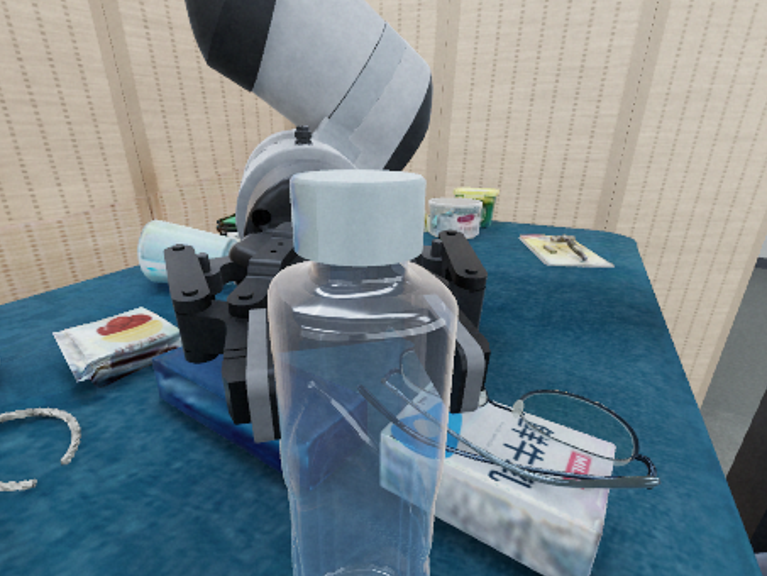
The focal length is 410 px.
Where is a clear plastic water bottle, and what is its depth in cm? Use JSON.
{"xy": [385, 465], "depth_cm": 10.4}
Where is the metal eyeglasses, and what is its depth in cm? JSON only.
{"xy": [600, 443], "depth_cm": 19.4}
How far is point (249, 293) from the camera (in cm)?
13.3
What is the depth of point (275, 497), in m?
0.231
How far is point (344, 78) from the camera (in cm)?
27.0
